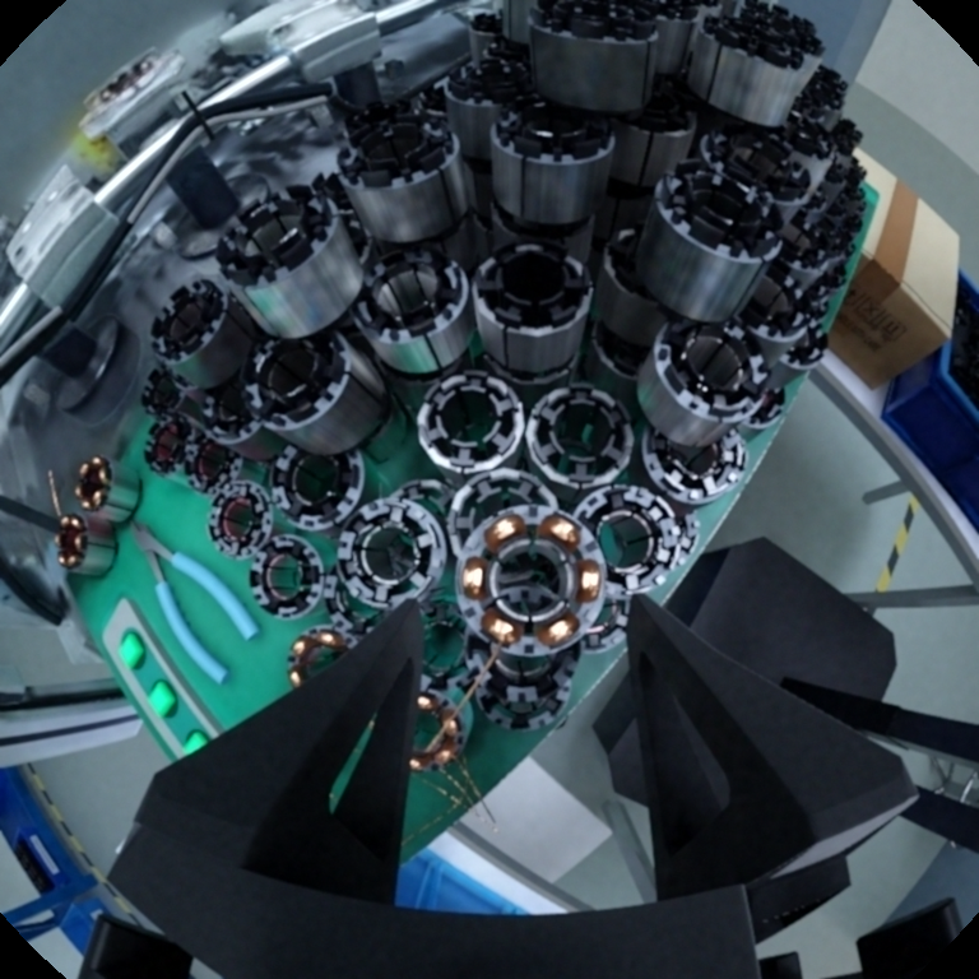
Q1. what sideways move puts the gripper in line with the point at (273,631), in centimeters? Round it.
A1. left by 12

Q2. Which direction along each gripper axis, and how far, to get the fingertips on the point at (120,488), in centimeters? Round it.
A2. left by 23, down by 2, forward by 9

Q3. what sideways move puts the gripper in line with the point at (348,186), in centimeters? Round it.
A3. left by 5

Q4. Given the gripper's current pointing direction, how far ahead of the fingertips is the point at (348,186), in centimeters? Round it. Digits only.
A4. 5

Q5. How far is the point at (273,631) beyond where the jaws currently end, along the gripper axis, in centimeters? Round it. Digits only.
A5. 6

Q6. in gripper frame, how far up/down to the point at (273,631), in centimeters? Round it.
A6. down by 8

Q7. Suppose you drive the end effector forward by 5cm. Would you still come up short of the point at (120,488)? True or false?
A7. true

